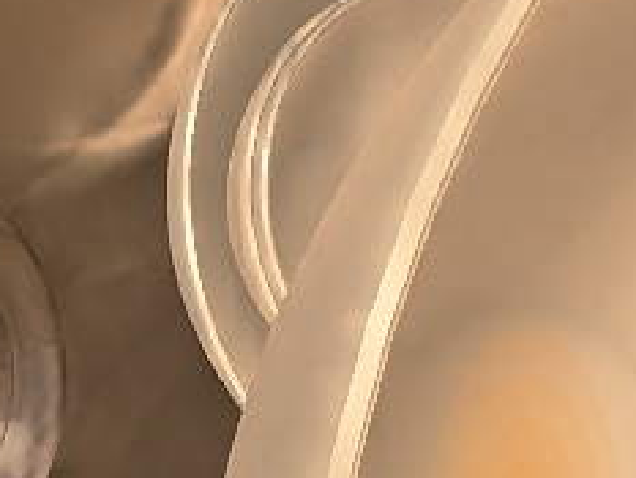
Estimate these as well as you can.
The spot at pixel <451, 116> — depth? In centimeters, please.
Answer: 11.2 cm
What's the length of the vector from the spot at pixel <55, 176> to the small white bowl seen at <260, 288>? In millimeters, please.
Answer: 64 mm
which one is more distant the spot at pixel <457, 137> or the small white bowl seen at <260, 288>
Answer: The small white bowl seen at <260, 288>
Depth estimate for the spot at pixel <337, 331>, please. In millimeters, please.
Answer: 110 mm
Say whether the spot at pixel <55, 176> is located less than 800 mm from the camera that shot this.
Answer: Yes
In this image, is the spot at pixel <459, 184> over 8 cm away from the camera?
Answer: Yes
